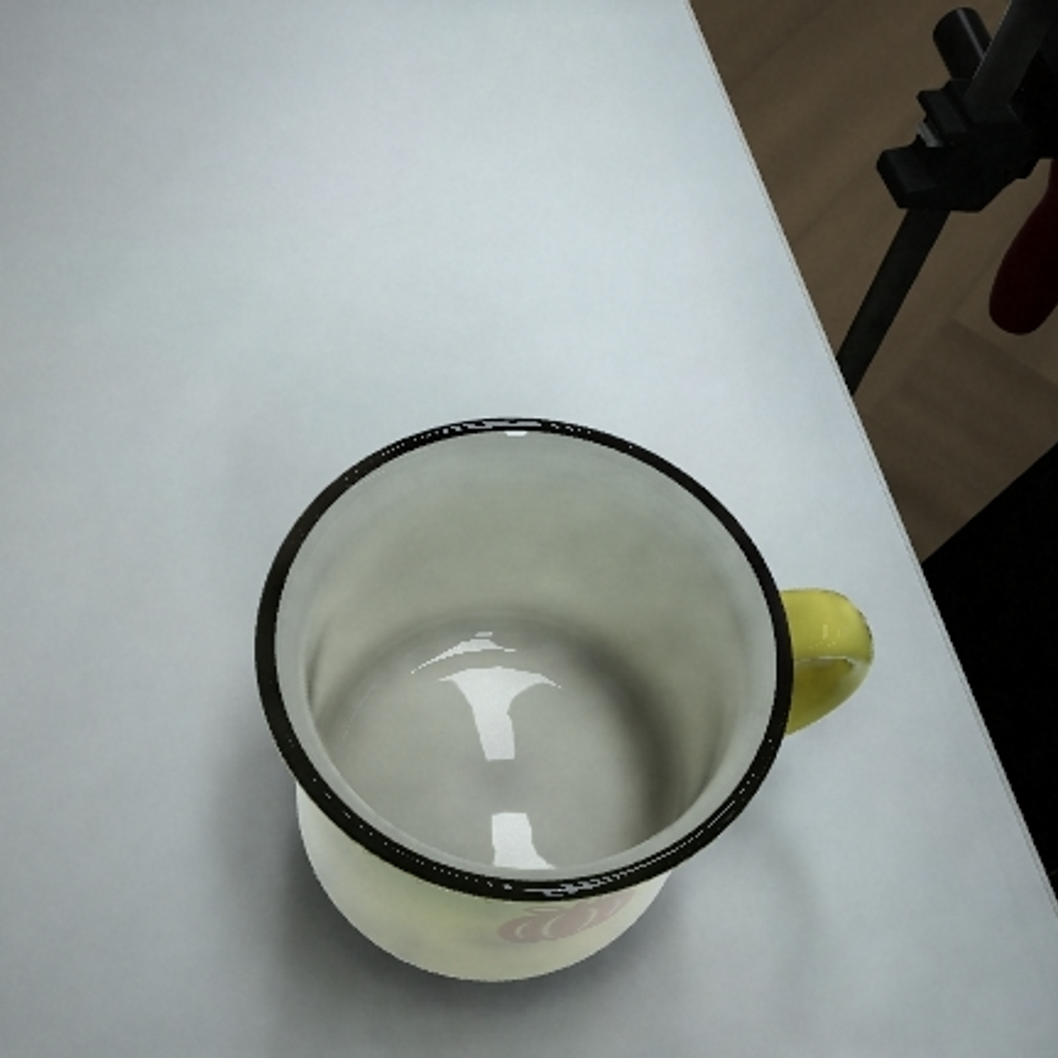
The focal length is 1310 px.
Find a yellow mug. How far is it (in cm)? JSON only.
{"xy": [586, 611], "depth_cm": 31.1}
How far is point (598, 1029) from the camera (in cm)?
29.0
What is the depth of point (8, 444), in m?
0.330
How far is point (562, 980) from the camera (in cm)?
29.3
